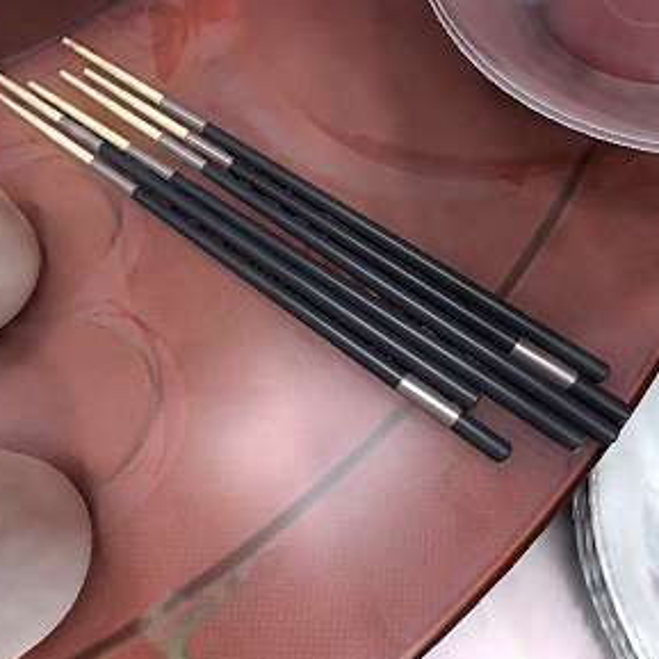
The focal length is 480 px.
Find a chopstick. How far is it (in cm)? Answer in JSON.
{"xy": [530, 409], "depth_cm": 16.1}
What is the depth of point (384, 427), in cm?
17.0
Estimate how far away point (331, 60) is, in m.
0.215
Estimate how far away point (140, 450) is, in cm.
17.2
